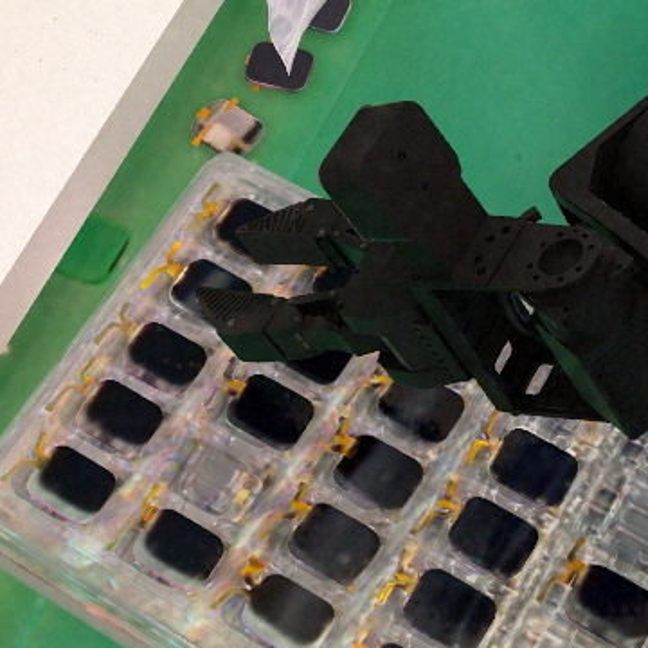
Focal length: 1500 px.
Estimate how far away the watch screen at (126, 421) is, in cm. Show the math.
True size ~ 4.5 cm
Edge pixels: (88, 398), (152, 437)
Size in pixels = sqrt((152 - 88)**2 + (437 - 398)**2) = 75 px
Depth = focal length * true size / size in pixels = 1500 * 4.5 / 75 = 90.0 cm
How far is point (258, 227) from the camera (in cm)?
85.5
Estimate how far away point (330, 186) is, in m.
0.64
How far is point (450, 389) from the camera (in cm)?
86.6
